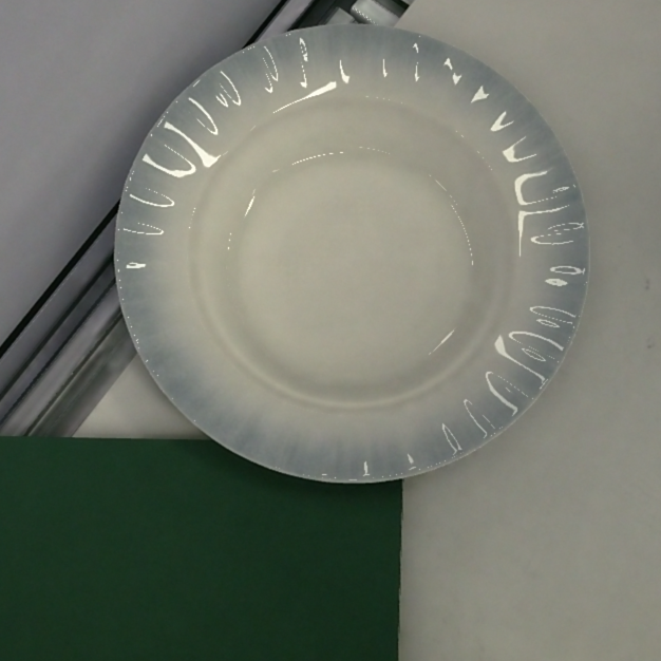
range to the white plate seen at (328, 185) (centimetres)	104
distance from the surface at (191, 31) to the surface at (227, 83) (centimetres)	4
the surface at (191, 31) depth from viewpoint (centimetres)	104
